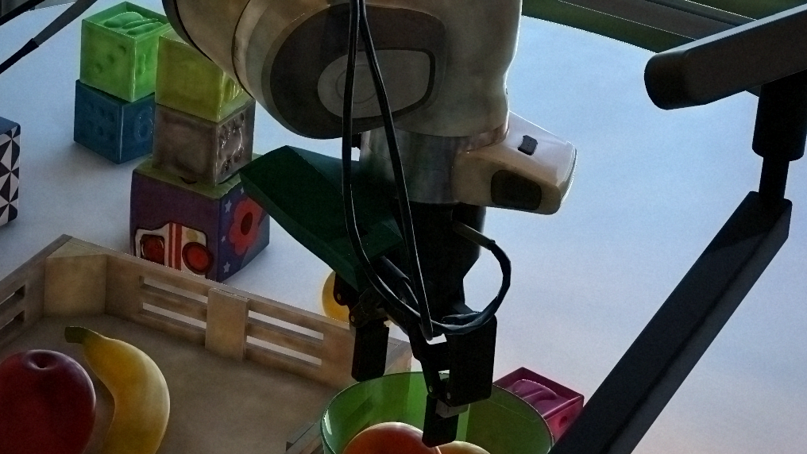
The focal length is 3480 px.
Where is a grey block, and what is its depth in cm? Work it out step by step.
Pixel: (215, 151)
Endpoints: (153, 138), (253, 144)
Apparent size = sqrt((253 - 153)^2 + (144 - 138)^2) = 100 px
Physical size: about 7.6 cm
Depth = focal length * physical size / apparent size = 3480 * 7.6 / 100 = 264.5 cm
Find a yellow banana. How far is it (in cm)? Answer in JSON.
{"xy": [135, 410], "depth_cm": 231.3}
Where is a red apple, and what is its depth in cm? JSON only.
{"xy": [27, 386], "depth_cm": 226.6}
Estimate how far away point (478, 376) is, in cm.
213.3
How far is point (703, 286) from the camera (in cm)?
177.1
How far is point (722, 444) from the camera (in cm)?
242.5
